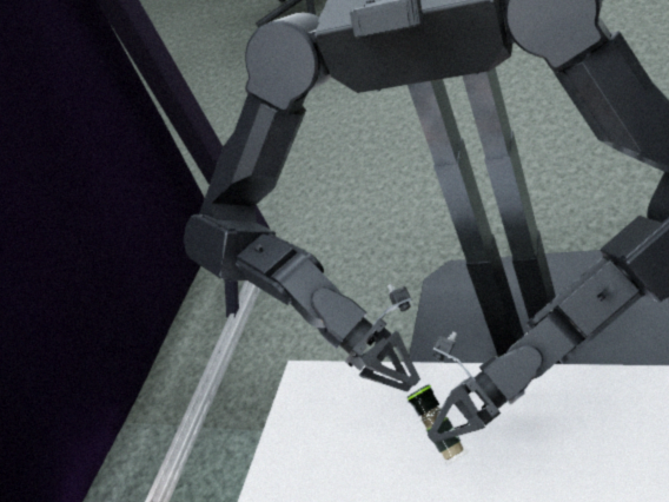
If you measured straight from the point at (x=143, y=408) to the dark cylindrical container at (x=422, y=396) with a ruler, what would you get in m? A rough figure will do.
=> 1.5 m.
Can you tell me which is farther away, the point at (x=143, y=408) or the dark cylindrical container at (x=422, y=396)?
=> The point at (x=143, y=408).
I want to know how far the point at (x=209, y=174) is from the point at (x=557, y=354). Measure in m. A rough figure will do.
=> 1.6 m.
what depth is the point at (x=389, y=215) at
Measure in m. A rough figure will do.
=> 2.7 m.
How much farther off is the point at (x=209, y=174) than the point at (x=557, y=354) in m? A rough figure will do.
=> 1.4 m.
Depth of the point at (x=264, y=357) minus depth of the point at (x=514, y=347) in m? A rough figure will do.
=> 1.3 m.
Check whether the distance from the camera to the point at (x=424, y=490) exceeds 1.7 m. Yes or no?
=> No.
